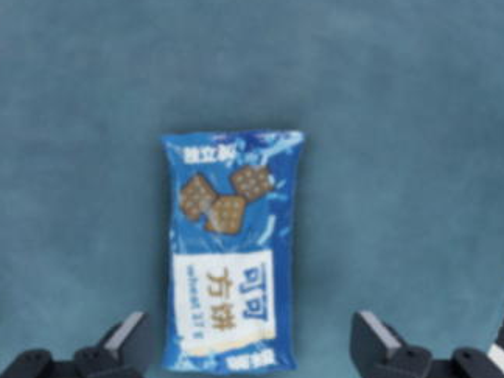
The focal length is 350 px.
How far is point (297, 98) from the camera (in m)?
0.157
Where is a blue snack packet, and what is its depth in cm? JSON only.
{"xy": [241, 187], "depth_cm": 14.7}
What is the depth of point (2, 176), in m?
0.161
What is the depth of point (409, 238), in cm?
16.6
